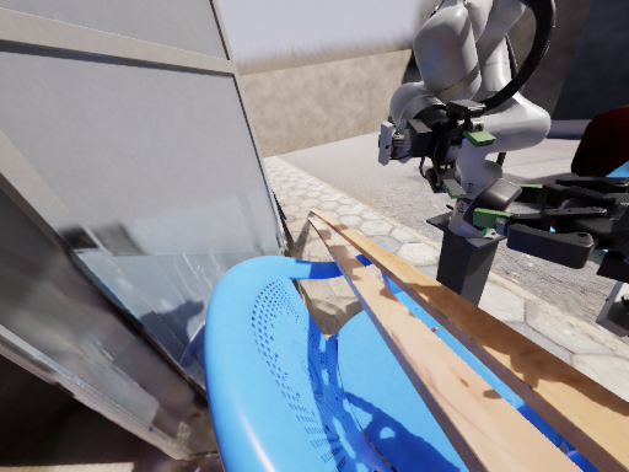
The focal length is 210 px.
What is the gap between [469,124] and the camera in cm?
31.5

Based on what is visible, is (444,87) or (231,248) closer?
(444,87)

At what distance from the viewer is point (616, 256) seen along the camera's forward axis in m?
0.208

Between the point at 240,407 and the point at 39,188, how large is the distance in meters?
0.336

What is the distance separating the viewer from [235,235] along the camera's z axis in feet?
2.006

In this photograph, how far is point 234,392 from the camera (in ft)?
0.676

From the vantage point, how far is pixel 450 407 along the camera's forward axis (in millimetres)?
168

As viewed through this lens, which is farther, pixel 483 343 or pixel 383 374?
pixel 383 374

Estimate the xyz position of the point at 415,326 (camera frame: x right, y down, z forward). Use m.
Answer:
(0.130, 0.116, 0.274)

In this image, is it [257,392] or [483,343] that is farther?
[483,343]

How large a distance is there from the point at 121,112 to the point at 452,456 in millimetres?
832

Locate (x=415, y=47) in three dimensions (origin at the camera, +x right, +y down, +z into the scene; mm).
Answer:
(199, -371, 421)

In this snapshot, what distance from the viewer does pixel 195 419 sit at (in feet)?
1.891

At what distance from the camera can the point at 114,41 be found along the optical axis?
33.0 cm

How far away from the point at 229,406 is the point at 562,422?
0.281m

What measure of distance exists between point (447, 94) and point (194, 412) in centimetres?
96.3

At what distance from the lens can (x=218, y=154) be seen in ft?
1.816
